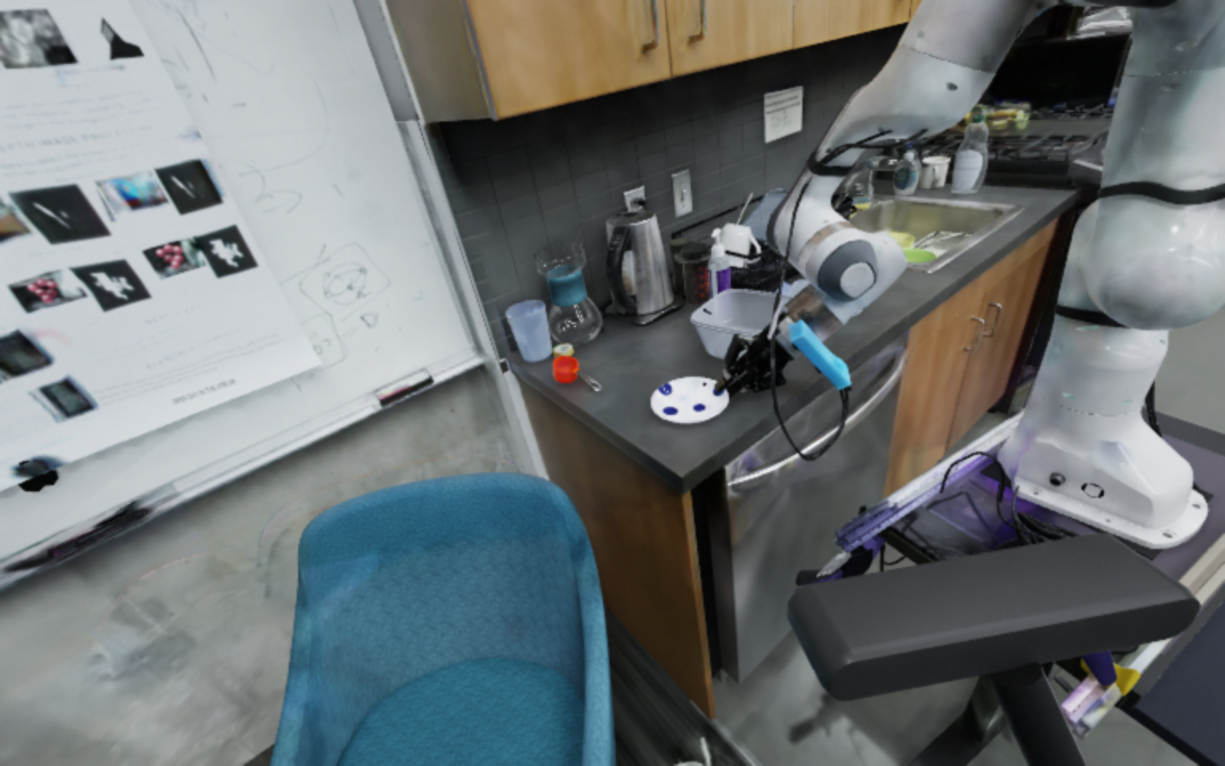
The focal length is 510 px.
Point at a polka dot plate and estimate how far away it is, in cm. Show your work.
Position in the image: (667, 398)
Edge pixels: (650, 399), (728, 399)
Size in the image = 728 - 650 = 78 px
Actual size ≈ 14.0 cm
Depth = focal length · actual size / size in the image = 510 · 14.0 / 78 = 91.5 cm
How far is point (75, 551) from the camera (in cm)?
92.4
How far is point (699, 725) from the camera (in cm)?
126.2
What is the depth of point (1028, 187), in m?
1.577
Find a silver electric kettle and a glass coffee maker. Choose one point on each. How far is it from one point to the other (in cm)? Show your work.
Silver electric kettle: at (645, 288), depth ≈ 119.8 cm
Glass coffee maker: at (570, 300), depth ≈ 114.2 cm
Offset across the image ≈ 17.7 cm
Depth offset = 119.8 - 114.2 = 5.6 cm
Straight-line distance = √(offset across the image² + depth offset²) = √(17.7² + 5.6²) = 18.6 cm
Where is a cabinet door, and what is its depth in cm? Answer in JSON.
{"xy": [988, 382], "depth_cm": 171.4}
